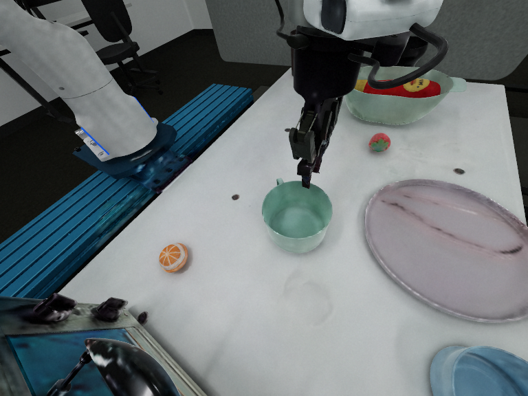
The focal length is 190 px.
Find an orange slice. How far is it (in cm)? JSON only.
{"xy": [172, 260], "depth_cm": 37.0}
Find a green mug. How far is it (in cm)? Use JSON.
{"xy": [294, 225], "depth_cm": 41.0}
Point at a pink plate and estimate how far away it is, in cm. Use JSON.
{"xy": [464, 251], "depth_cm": 33.6}
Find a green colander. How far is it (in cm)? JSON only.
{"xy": [375, 111], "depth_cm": 52.4}
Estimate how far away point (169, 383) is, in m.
0.147
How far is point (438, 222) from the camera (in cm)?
37.2
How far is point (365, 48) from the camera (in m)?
0.163
